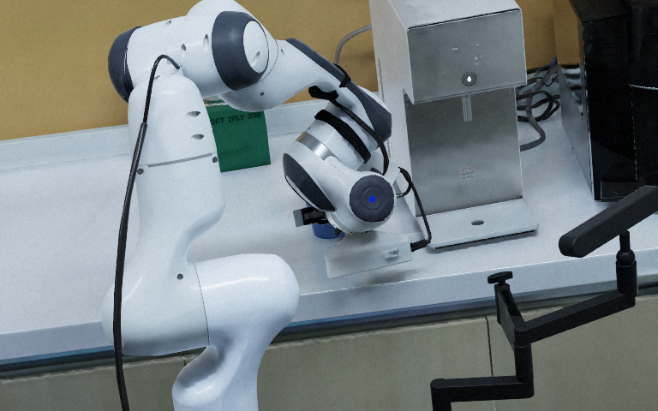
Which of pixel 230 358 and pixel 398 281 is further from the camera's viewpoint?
pixel 398 281

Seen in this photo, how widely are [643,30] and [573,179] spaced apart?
341mm

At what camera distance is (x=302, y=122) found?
13.067 feet

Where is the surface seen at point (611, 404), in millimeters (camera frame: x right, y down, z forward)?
(449, 317, 3593)

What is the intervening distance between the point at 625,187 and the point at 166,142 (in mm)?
976

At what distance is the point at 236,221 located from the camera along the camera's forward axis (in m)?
3.70

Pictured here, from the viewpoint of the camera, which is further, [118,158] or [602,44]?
[118,158]

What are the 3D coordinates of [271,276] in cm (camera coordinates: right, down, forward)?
(-7.4, 9.2, 289.4)

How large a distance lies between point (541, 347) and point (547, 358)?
0.078ft

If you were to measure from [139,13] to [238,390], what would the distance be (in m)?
1.14

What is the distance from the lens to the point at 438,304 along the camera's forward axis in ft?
11.53

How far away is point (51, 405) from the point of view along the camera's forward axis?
3.52 meters

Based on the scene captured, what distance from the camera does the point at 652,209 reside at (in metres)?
3.03

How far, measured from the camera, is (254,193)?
3.78 m

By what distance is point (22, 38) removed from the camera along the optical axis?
3.90 meters

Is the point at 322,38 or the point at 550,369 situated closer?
the point at 550,369

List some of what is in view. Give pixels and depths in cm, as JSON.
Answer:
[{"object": "hose", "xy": [343, 40], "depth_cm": 385.4}, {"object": "drip tray", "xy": [467, 239], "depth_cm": 350.9}]

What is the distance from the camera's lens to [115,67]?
295.8cm
